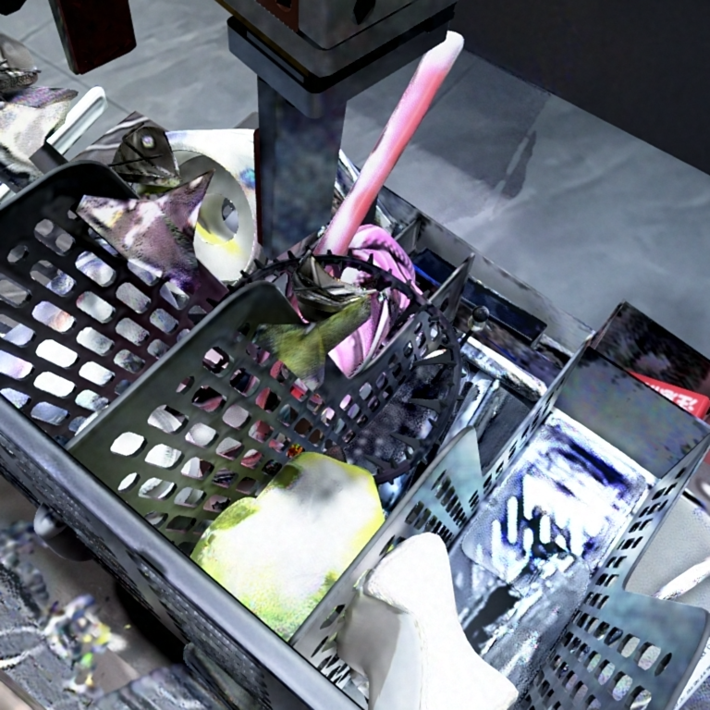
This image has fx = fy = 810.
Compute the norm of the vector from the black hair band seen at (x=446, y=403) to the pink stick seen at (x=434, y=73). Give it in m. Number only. 0.19
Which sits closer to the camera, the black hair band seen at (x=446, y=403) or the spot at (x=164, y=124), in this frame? black hair band seen at (x=446, y=403)
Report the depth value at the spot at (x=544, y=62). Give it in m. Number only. 1.71
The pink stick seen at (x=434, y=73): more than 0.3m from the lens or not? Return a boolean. true
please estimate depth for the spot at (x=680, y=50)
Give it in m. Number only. 1.51
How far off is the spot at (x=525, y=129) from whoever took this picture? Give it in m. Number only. 1.70
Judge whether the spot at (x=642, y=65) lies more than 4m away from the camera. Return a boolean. false
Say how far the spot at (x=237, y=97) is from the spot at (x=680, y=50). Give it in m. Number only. 0.88
